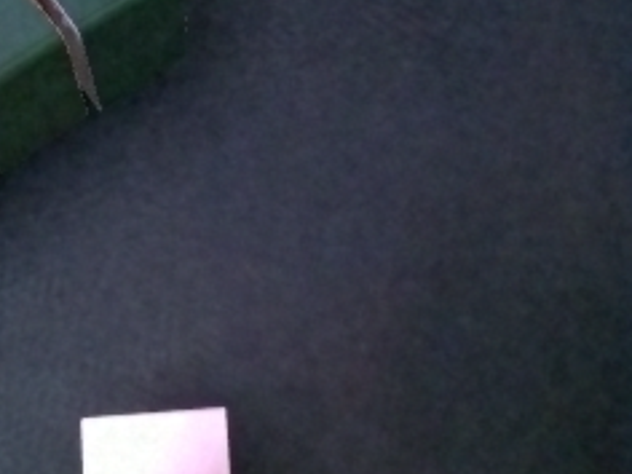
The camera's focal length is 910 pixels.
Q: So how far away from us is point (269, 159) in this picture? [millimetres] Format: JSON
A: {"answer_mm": 182}
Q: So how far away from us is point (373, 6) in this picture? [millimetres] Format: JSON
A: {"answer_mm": 193}
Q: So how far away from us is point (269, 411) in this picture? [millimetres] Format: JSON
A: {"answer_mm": 171}
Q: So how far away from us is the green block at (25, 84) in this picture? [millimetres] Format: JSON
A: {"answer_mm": 147}
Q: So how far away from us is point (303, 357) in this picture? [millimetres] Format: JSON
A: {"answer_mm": 175}
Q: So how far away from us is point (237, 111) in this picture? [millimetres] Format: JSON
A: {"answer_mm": 184}
